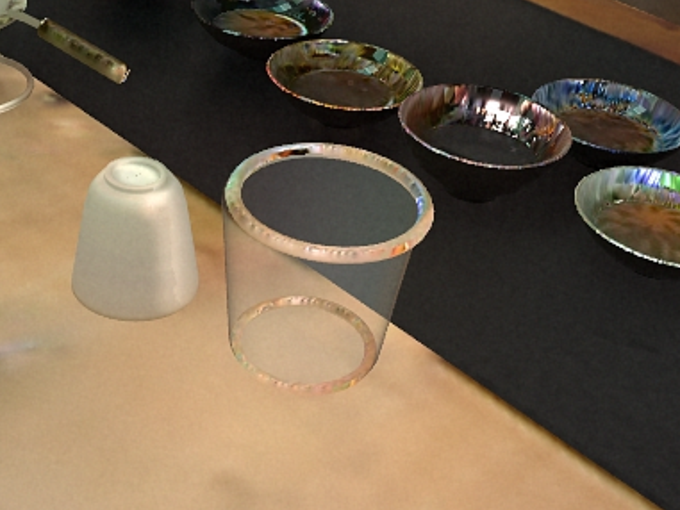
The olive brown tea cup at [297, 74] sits 58.8 cm from the camera.
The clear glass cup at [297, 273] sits 35.3 cm from the camera.
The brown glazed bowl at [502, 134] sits 54.5 cm from the camera.
